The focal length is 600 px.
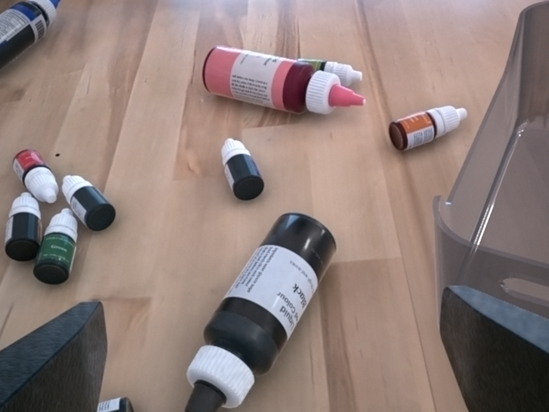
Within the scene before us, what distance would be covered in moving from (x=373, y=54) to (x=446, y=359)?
269mm

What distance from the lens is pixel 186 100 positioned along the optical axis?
451 millimetres

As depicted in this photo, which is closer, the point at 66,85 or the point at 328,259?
the point at 328,259

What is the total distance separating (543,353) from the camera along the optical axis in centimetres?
7.7

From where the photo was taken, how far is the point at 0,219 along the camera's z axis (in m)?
0.376

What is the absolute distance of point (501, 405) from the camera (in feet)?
0.289

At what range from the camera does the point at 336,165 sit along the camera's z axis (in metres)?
0.379

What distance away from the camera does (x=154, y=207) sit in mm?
368

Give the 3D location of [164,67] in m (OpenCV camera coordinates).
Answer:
(-0.090, -0.114, 0.490)

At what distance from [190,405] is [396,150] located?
212 millimetres

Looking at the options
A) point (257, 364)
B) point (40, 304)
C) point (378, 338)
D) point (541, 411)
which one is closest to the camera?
point (541, 411)

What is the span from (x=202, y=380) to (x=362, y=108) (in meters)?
0.238

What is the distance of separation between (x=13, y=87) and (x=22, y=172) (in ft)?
0.490

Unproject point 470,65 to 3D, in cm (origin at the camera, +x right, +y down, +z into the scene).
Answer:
(14.2, -10.2, 44.3)

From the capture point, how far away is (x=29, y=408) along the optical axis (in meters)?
0.072

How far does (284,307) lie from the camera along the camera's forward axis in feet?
0.884

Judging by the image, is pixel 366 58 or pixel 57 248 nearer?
pixel 57 248
